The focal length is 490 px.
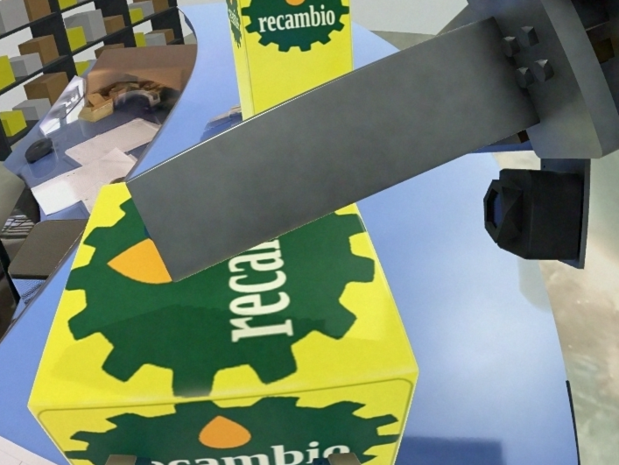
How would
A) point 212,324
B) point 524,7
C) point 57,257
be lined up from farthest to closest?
1. point 57,257
2. point 212,324
3. point 524,7

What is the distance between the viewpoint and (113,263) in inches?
4.53

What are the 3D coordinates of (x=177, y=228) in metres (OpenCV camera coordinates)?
(-0.026, -0.001, 0.094)

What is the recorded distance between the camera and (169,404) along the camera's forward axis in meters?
0.083

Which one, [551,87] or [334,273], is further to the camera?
[334,273]

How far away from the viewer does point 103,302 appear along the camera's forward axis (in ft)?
0.339

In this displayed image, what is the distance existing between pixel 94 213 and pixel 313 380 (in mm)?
87

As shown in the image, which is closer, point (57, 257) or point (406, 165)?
point (406, 165)

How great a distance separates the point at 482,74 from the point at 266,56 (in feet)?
0.782

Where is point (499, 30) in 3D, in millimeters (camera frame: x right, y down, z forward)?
(38, -40, 88)

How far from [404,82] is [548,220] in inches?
2.42

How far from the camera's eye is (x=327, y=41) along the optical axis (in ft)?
1.014

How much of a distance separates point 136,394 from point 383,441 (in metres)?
0.054

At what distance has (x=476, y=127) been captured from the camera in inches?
3.57

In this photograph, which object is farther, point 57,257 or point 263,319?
point 57,257

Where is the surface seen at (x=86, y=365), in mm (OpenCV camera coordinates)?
(-44, 26, 88)

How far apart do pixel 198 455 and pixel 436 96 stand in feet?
0.285

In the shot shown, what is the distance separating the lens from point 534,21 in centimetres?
7.5

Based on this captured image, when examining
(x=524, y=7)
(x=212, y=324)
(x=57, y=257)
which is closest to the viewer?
(x=524, y=7)

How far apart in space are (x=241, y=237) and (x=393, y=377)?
0.039 metres

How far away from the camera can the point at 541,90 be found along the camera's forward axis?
3.32 inches

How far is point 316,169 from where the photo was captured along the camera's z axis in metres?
0.092

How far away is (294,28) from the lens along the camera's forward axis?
299mm
